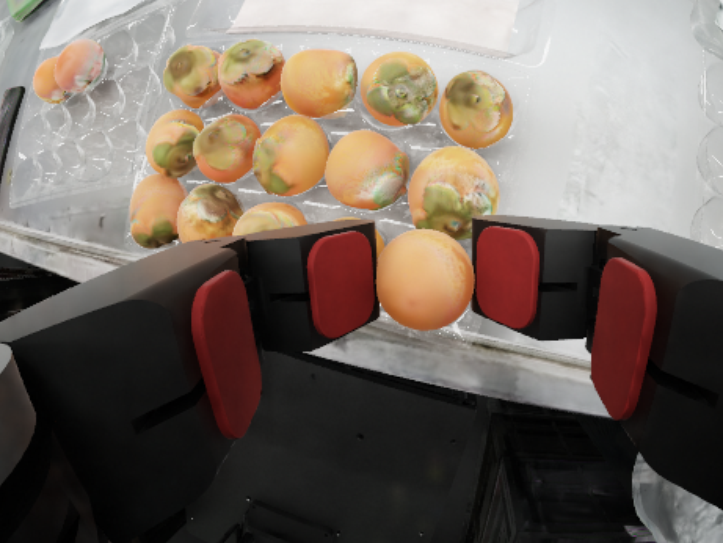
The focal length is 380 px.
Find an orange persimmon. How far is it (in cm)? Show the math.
Location: (428, 270)
Endpoints: (425, 229), (425, 330)
Apparent size = 330 - 229 = 101 px
True size ≈ 3.8 cm
Distance = focal length * true size / apparent size = 380 * 3.8 / 101 = 14.3 cm
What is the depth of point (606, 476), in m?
0.583
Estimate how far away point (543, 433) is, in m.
0.757
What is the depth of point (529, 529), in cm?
42.8
